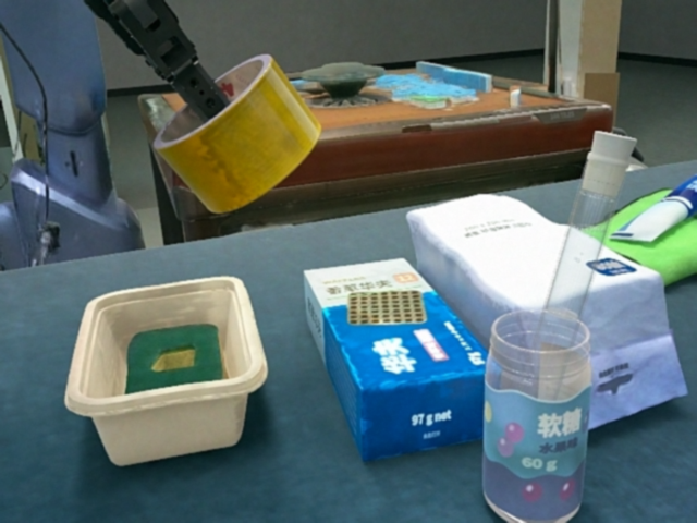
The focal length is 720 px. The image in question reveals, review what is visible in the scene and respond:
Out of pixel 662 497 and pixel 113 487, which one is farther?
pixel 113 487

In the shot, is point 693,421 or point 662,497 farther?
point 693,421

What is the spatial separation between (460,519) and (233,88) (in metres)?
0.30

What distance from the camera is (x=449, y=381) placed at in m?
0.46

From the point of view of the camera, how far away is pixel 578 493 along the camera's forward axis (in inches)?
15.50

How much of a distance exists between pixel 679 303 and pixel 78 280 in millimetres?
611

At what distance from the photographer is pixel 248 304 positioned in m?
0.55

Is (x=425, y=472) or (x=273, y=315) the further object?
(x=273, y=315)

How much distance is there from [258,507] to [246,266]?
39.9 cm

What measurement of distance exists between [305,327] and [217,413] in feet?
0.64

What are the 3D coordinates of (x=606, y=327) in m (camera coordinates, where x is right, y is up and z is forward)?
(0.170, -0.043, 0.473)

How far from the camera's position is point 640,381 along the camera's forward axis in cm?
48.1

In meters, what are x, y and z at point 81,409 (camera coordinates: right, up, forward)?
(-0.161, -0.089, 0.432)

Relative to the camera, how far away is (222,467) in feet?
1.53

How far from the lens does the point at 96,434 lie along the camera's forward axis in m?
0.51

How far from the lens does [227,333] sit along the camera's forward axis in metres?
0.60

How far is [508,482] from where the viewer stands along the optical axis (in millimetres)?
388
